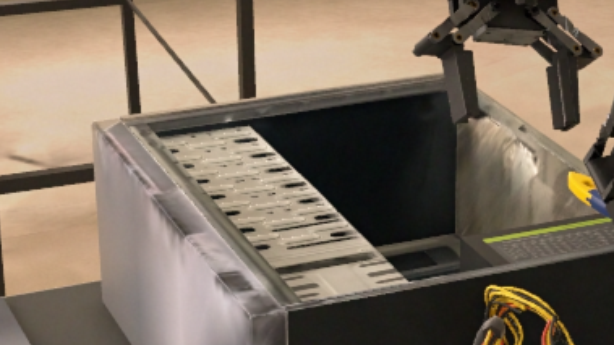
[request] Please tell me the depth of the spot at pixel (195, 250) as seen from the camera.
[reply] 1.38 metres
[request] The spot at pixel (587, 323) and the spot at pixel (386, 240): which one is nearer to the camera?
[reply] The spot at pixel (587, 323)
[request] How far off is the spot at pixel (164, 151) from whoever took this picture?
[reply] 1.57 metres
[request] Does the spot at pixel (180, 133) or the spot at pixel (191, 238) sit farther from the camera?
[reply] The spot at pixel (180, 133)
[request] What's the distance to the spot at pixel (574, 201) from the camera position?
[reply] 1.56 metres
